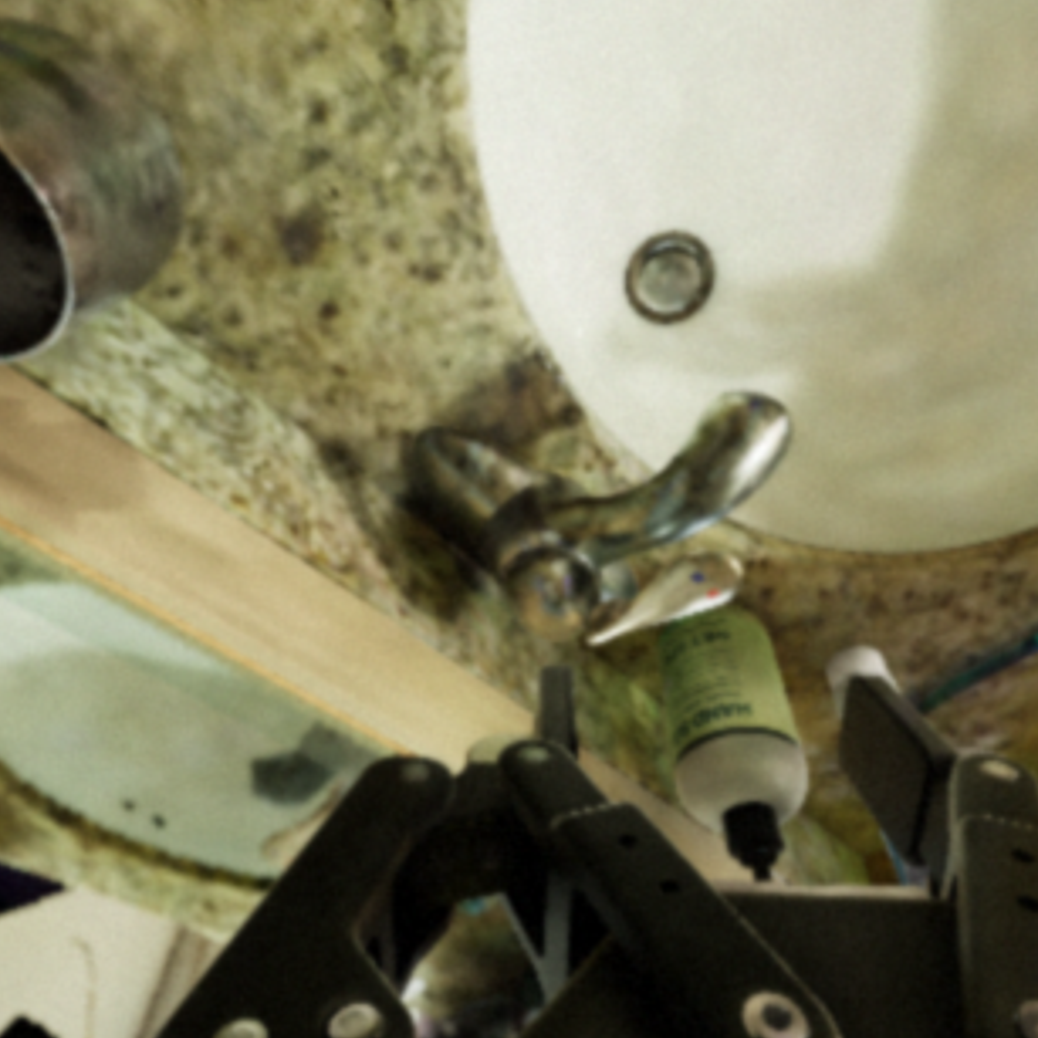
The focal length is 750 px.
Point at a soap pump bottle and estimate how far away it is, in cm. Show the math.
Pixel: (715, 650)
Edge pixels: (673, 760), (793, 730)
Apparent size = sqrt((793 - 673)^2 + (760 - 730)^2) = 124 px
True size ≈ 6.2 cm
Distance from the camera = focal length * true size / apparent size = 750 * 6.2 / 124 = 37.5 cm
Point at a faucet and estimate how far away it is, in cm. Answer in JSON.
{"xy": [708, 478], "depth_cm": 30.1}
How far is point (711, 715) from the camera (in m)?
0.39
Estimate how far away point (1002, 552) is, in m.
0.43
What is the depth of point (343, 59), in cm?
27.6
